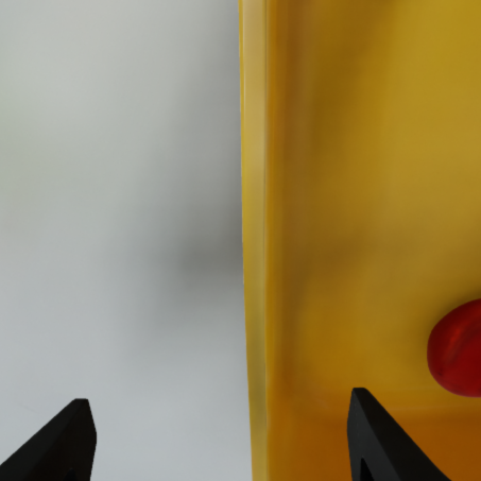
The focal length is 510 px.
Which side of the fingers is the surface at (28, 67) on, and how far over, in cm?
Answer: 6.0 centimetres to the left
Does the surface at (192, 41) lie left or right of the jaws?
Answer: left
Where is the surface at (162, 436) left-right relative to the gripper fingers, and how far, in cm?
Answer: 3.6 centimetres to the left
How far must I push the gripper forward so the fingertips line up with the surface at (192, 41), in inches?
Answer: about 3.3 inches
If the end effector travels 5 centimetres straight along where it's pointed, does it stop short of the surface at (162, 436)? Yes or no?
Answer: yes
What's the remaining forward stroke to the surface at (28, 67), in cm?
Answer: about 8.0 centimetres
